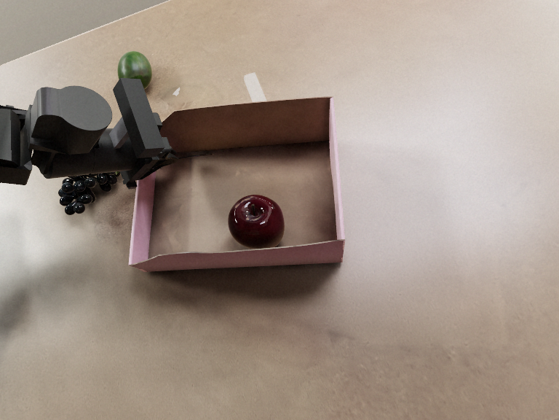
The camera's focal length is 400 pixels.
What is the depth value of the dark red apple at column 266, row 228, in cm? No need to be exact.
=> approximately 53 cm
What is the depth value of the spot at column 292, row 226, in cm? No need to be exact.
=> approximately 61 cm
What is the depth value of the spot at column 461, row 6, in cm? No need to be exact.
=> approximately 72 cm
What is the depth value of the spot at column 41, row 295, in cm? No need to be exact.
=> approximately 63 cm
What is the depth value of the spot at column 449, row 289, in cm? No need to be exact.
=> approximately 55 cm
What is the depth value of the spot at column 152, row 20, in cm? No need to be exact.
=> approximately 80 cm
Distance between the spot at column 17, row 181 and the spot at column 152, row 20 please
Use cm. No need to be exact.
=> approximately 50 cm
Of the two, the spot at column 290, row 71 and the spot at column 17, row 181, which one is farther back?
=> the spot at column 290, row 71
